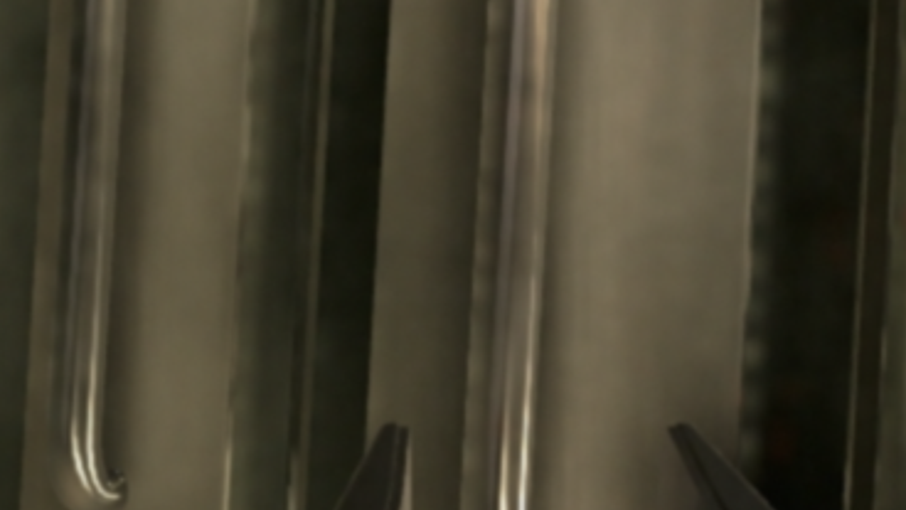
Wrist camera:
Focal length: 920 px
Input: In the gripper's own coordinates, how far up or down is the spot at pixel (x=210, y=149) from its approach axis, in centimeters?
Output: up by 2.2
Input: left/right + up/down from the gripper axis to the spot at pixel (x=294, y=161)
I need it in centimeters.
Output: left by 3.5 and up by 2.1
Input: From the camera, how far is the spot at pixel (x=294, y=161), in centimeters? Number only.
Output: 15.2
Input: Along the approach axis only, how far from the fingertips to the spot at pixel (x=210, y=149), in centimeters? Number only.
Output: 7.4
